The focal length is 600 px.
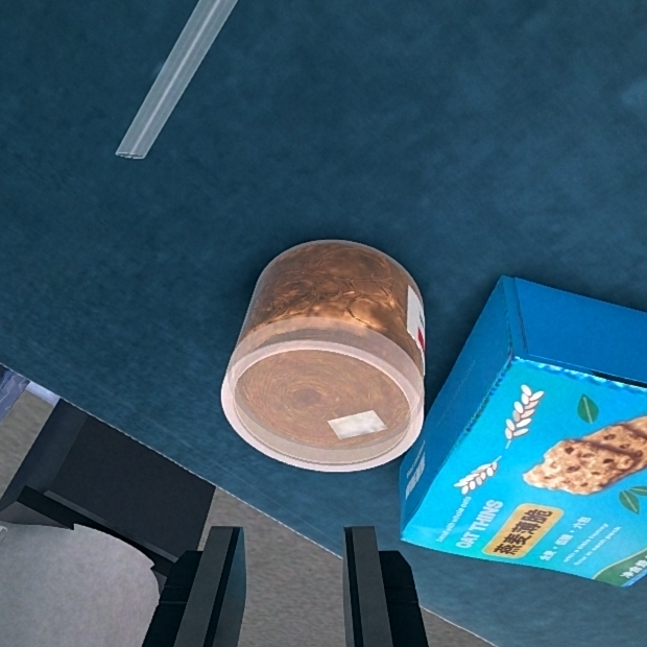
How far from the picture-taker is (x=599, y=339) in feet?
0.812

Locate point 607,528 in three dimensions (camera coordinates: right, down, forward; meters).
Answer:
(0.146, 0.106, 0.307)

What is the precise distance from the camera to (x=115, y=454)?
512 millimetres

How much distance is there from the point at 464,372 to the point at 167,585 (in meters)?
0.195

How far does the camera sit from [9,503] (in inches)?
17.94

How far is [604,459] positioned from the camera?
0.881 feet

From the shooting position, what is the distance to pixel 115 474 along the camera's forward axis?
503 mm

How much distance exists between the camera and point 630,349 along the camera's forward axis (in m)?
0.247

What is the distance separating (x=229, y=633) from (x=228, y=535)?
0.019m

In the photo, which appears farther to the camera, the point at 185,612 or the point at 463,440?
the point at 463,440

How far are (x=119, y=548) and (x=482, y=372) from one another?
35.4cm

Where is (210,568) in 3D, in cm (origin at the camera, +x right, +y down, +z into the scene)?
(-2.3, 4.9, 11.9)

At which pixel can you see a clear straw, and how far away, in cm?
[214,4], 19.6 cm

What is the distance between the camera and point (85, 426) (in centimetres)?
50.4

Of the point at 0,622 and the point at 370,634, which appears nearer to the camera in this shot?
the point at 370,634

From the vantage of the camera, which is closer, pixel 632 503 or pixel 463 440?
pixel 463 440

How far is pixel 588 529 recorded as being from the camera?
0.310 m

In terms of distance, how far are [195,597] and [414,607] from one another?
42 mm
